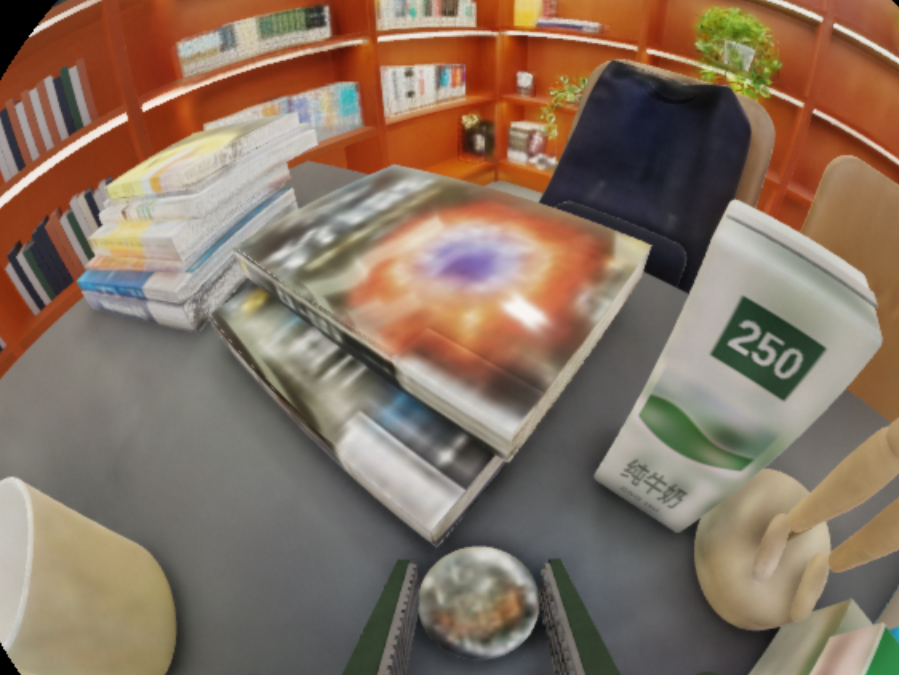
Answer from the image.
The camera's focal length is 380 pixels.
Distance from the jaw tips to the book at pixel (x=527, y=319) along the approach axis? Answer in cm.
Something like 4.6 centimeters.
What is the lateral distance, with direction, from the gripper tips to the book at pixel (x=527, y=319)? Answer in cm.
My estimate is 2.2 centimeters right.
From the end effector's own viewpoint, up or down to point at the book at pixel (x=527, y=319)?
Move up in the image.
